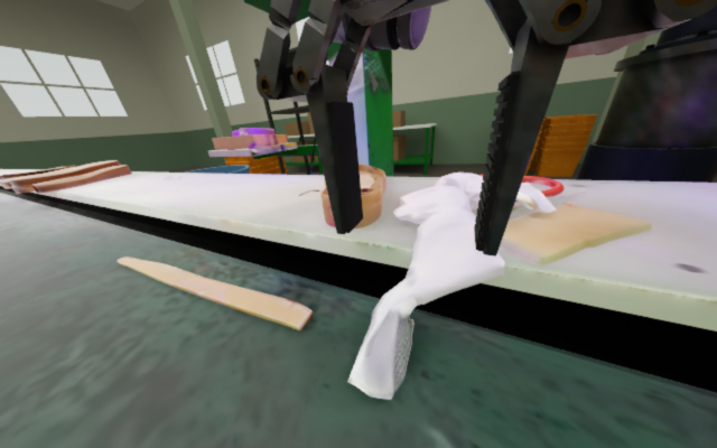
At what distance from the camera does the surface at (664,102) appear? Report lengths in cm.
approximately 36.0 cm
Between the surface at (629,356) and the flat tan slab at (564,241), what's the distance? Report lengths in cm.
approximately 7.8 cm
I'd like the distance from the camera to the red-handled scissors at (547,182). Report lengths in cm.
approximately 27.4 cm
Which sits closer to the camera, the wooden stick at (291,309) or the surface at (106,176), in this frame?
the wooden stick at (291,309)
